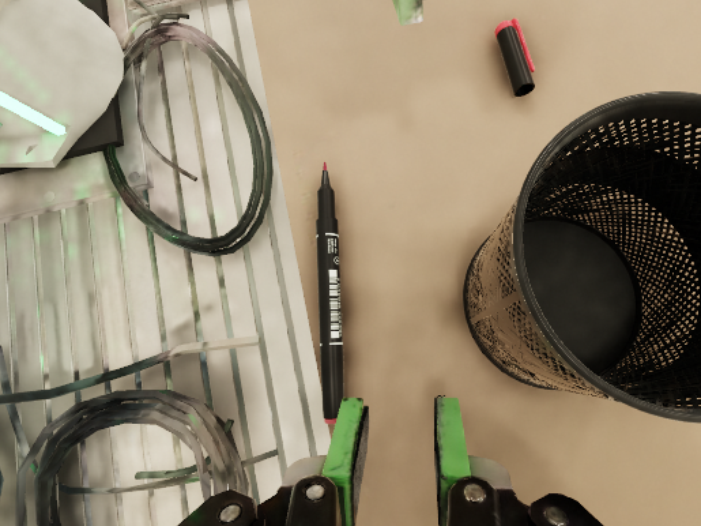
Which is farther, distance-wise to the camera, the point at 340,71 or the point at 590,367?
the point at 340,71

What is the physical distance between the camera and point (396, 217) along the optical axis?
0.205m

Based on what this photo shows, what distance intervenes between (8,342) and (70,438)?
11.2 centimetres

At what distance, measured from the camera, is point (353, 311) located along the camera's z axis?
0.648 ft

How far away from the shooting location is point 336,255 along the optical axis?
19.6 cm

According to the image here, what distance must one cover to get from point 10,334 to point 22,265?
6.0 cm

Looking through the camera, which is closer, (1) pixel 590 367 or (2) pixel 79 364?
(1) pixel 590 367

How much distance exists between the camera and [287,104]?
22.8cm

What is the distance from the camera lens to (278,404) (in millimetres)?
334

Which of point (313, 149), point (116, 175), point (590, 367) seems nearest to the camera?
point (590, 367)

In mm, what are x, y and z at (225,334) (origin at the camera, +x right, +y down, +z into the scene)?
(-97, 61, 354)

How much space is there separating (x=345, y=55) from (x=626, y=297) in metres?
0.190

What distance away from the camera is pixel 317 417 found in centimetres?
32.6

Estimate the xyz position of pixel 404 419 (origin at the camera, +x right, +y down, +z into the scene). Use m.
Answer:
(0.028, 0.072, 0.183)

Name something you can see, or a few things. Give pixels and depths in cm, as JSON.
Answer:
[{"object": "black mesh pen holder", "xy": [546, 290], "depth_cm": 18.3}]

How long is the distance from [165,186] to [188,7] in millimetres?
185

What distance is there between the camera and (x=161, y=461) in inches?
13.32

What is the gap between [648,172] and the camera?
0.430 feet
